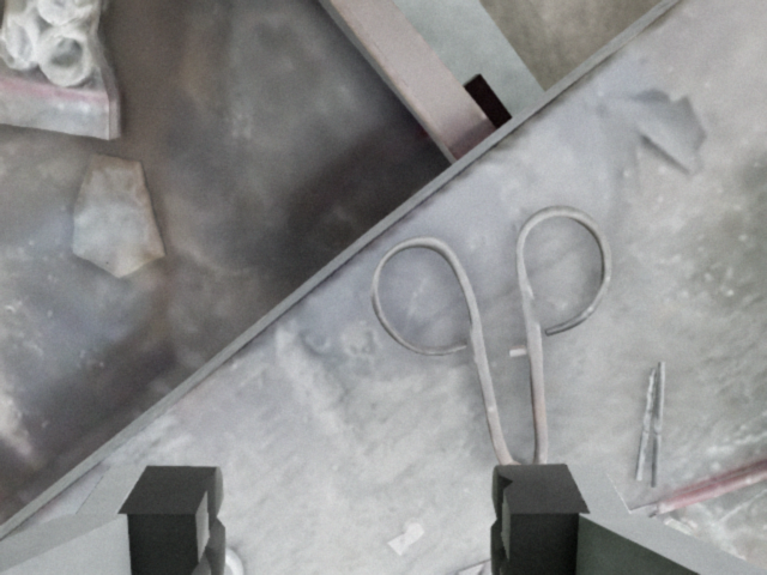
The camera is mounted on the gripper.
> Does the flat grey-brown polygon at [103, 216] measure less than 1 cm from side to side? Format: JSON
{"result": false}
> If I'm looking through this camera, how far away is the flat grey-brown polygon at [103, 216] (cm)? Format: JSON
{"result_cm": 36.3}
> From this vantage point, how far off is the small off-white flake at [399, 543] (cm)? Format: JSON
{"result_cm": 27.9}
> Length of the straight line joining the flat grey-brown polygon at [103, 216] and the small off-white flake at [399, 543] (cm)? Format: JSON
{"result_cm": 18.3}
